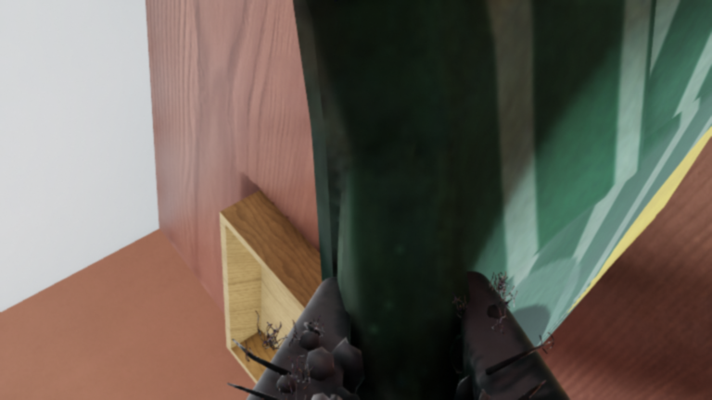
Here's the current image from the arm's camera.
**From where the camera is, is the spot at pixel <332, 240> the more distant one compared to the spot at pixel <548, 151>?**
No.

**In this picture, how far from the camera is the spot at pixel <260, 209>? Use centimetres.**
66 centimetres.

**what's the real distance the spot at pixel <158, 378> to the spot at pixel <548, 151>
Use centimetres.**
80 centimetres.

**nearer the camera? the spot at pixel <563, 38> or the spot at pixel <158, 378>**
The spot at pixel <563, 38>.

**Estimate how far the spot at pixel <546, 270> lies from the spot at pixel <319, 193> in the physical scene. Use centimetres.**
10 centimetres.

